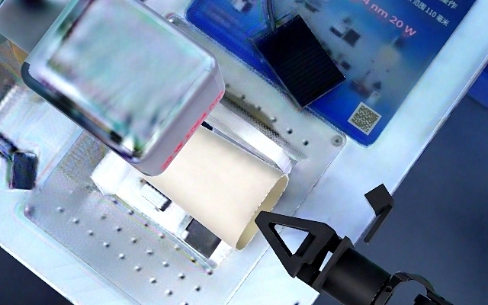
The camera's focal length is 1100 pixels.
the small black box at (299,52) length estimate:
10 centimeters
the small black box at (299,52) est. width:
7 centimeters
